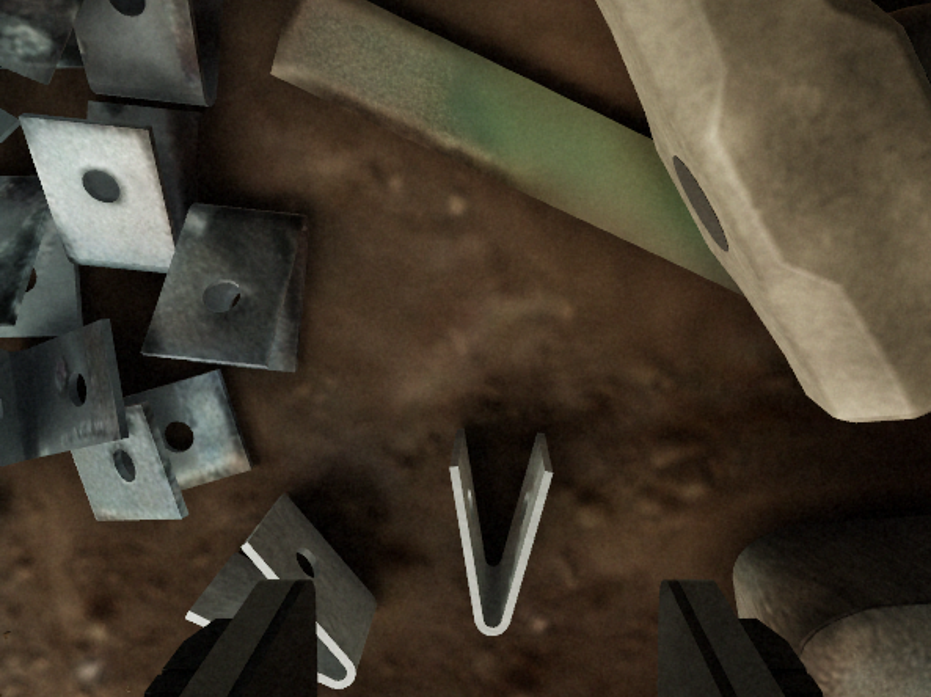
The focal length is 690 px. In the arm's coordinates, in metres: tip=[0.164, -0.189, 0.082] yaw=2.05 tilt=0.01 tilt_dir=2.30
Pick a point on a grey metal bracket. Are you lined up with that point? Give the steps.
Grey metal bracket: pixel (503, 589)
Spot straight below the gripper: (492, 438)
Error right in the picture ~ 0.003 m
Error up in the picture ~ -0.033 m
Picture right, in the arm's axes = (cos(yaw), sin(yaw)) = (cos(2.05), sin(2.05)) = (-0.461, 0.887)
Picture up, in the arm's axes = (-sin(yaw), cos(yaw)) = (-0.887, -0.461)
Move = error right * picture right + error up * picture up = 0.003 * (-0.461, 0.887) + (-0.033) * (-0.887, -0.461) = (0.028, 0.018) m
Target = tip + move = (0.164, -0.189) + (0.028, 0.018) = (0.192, -0.171) m
Distance to move = sqrt(0.028**2 + 0.018**2) = 0.033 m
Lined up (within 0.02 m)? 0.033 >= 0.02, so no
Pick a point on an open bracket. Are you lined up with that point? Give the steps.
Open bracket: pixel (153, 478)
Spot straight below the gripper: (492, 438)
Error right in the picture ~ -0.080 m
Error up in the picture ~ 0.000 m
Picture right, in the arm's axes = (cos(yaw), sin(yaw)) = (cos(2.05), sin(2.05)) = (-0.461, 0.887)
Picture up, in the arm's axes = (-sin(yaw), cos(yaw)) = (-0.887, -0.461)
Move = error right * picture right + error up * picture up = -0.080 * (-0.461, 0.887) + 0.000 * (-0.887, -0.461) = (0.037, -0.071) m
Target = tip + move = (0.164, -0.189) + (0.037, -0.071) = (0.201, -0.260) m
Distance to move = sqrt(0.037**2 + (-0.071)**2) = 0.080 m
Lined up (within 0.02 m)? 0.080 >= 0.02, so no
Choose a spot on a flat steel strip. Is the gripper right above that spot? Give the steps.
Flat steel strip: pixel (550, 156)
Spot straight below the gripper: (492, 438)
Error right in the picture ~ 0.015 m
Error up in the picture ~ 0.077 m
Picture right, in the arm's axes = (cos(yaw), sin(yaw)) = (cos(2.05), sin(2.05)) = (-0.461, 0.887)
Picture up, in the arm's axes = (-sin(yaw), cos(yaw)) = (-0.887, -0.461)
Move = error right * picture right + error up * picture up = 0.015 * (-0.461, 0.887) + 0.077 * (-0.887, -0.461) = (-0.075, -0.022) m
Target = tip + move = (0.164, -0.189) + (-0.075, -0.022) = (0.089, -0.211) m
Distance to move = sqrt((-0.075)**2 + (-0.022)**2) = 0.078 m
Lined up (within 0.02 m)? 0.078 >= 0.02, so no
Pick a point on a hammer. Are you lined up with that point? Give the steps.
Hammer: pixel (839, 253)
Spot straight below the gripper: (492, 438)
Error right in the picture ~ 0.068 m
Error up in the picture ~ 0.054 m
Picture right, in the arm's axes = (cos(yaw), sin(yaw)) = (cos(2.05), sin(2.05)) = (-0.461, 0.887)
Picture up, in the arm's axes = (-sin(yaw), cos(yaw)) = (-0.887, -0.461)
Move = error right * picture right + error up * picture up = 0.068 * (-0.461, 0.887) + 0.054 * (-0.887, -0.461) = (-0.079, 0.035) m
Target = tip + move = (0.164, -0.189) + (-0.079, 0.035) = (0.085, -0.154) m
Distance to move = sqrt((-0.079)**2 + 0.035**2) = 0.086 m
Lined up (within 0.02 m)? 0.086 >= 0.02, so no
